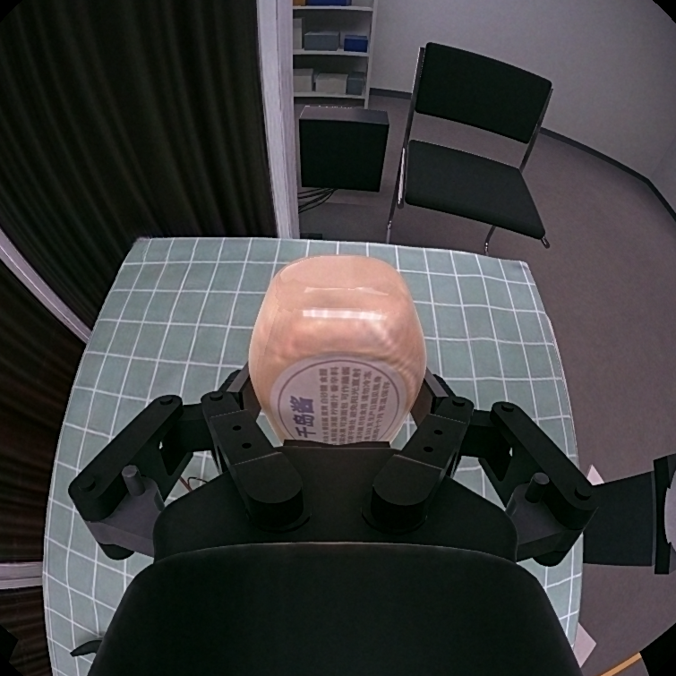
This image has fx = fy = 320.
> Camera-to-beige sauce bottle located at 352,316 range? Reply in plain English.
I'd say 9.3 centimetres.
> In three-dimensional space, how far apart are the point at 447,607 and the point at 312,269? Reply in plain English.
9.9 centimetres
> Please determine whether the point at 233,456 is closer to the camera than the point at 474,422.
yes
